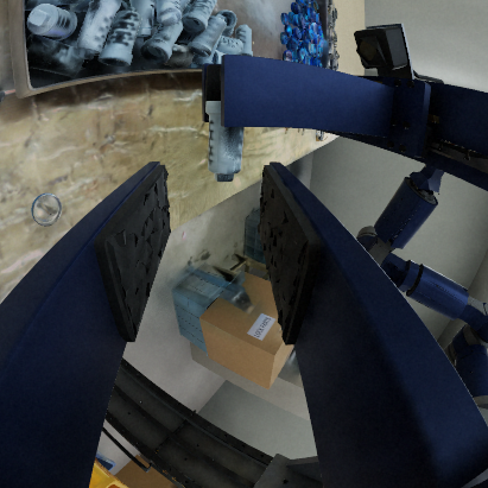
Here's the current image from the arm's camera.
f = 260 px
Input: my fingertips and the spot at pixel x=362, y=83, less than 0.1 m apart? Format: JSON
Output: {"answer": true}
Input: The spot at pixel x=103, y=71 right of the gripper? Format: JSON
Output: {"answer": false}
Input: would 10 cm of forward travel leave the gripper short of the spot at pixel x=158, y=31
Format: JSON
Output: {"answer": false}
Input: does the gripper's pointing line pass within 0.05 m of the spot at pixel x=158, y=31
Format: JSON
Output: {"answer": false}
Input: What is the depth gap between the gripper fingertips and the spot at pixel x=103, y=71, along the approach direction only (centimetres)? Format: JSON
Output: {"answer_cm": 6.6}
